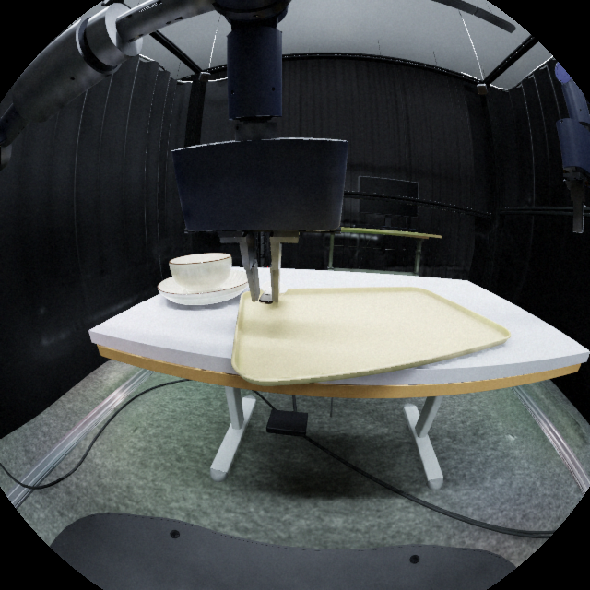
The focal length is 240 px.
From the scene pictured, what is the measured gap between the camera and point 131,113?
0.993 meters

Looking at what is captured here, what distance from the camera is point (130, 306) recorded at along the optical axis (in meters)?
1.295

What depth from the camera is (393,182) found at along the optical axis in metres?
1.773

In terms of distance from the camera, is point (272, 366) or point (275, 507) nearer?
point (272, 366)

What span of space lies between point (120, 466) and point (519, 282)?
2.335 meters

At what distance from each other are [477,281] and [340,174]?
1.714m

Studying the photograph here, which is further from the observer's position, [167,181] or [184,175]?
[167,181]

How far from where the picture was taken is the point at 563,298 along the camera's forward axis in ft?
2.362

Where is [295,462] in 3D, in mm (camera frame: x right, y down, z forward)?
(2, 566, 685)

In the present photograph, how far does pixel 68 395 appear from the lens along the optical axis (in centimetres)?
77.9

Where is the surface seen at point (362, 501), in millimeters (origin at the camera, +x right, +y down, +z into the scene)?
(202, 618, 518)

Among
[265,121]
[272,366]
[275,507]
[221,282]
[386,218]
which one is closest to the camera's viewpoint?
[265,121]

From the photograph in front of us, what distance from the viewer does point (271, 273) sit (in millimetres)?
262

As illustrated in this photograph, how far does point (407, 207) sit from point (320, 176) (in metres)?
1.990

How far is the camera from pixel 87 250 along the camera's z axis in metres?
0.985

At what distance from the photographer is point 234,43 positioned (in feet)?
0.366

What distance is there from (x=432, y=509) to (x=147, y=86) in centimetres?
252.8
